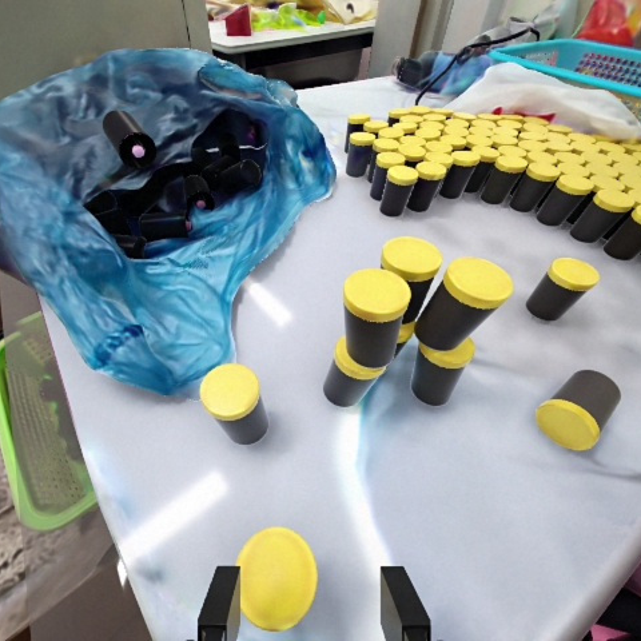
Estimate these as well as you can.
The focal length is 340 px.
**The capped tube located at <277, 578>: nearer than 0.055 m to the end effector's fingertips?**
Yes.

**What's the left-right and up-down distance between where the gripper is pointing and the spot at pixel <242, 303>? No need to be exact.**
Left: 0.05 m, then up: 0.10 m.

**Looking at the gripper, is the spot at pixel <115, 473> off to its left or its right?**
Left.

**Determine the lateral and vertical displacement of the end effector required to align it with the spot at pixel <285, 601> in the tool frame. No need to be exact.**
Left: 0.01 m, then down: 0.02 m.

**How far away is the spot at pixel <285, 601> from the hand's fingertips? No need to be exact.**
Approx. 0.03 m.

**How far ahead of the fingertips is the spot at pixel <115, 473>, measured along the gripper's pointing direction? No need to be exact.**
Approx. 0.10 m.

